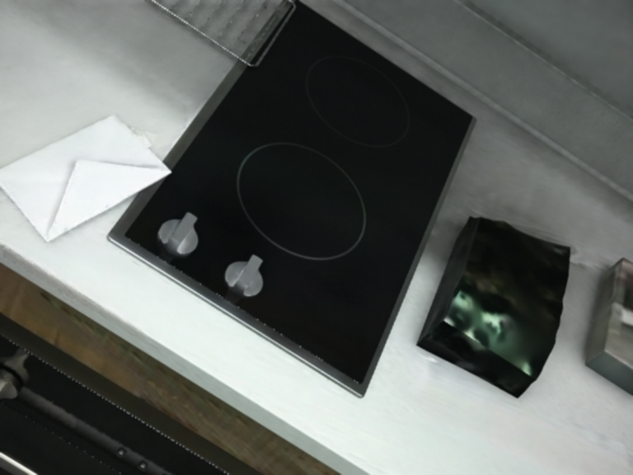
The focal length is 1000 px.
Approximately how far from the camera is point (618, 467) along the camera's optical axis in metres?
1.102

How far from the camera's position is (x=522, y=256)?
1.143 meters

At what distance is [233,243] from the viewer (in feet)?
3.391

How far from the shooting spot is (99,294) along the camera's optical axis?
938 millimetres

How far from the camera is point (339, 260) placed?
108.4 centimetres

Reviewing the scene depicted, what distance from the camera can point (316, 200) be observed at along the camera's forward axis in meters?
1.119

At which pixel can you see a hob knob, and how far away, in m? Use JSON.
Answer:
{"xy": [182, 234], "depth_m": 0.983}

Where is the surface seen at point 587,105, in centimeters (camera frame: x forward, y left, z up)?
(132.2, -35.9, 17.6)

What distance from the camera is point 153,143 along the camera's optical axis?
1.070 meters

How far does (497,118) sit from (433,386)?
461 mm

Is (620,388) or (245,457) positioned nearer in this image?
(245,457)

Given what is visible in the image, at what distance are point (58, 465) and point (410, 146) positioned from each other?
572 mm

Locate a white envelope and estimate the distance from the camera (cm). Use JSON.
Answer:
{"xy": [83, 164], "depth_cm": 100.0}

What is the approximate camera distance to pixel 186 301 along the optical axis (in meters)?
0.977

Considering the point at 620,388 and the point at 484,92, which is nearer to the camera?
the point at 620,388

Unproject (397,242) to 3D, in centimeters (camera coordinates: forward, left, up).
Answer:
(113.7, -9.3, -0.6)

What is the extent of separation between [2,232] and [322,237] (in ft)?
1.119

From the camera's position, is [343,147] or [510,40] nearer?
[343,147]

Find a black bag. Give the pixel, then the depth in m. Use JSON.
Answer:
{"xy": [499, 343], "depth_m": 1.053}

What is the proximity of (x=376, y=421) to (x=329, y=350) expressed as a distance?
0.281ft
